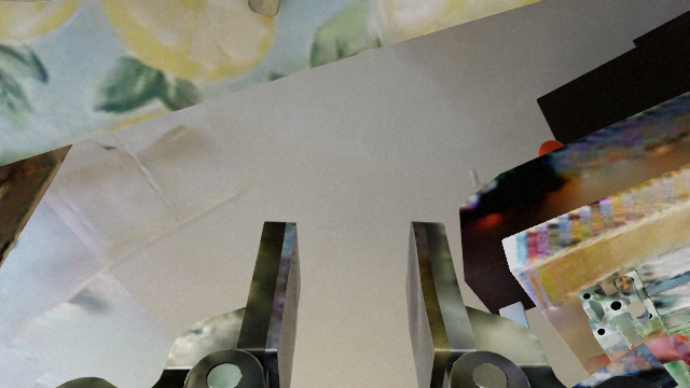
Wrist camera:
lateral move to align with pixel (x=436, y=25) (mm; use signs: + is right): +40
lateral move to align with pixel (x=481, y=289) (mm; use signs: + is right): +100
lateral move to align with pixel (x=501, y=266) (mm; count right as positive): +110
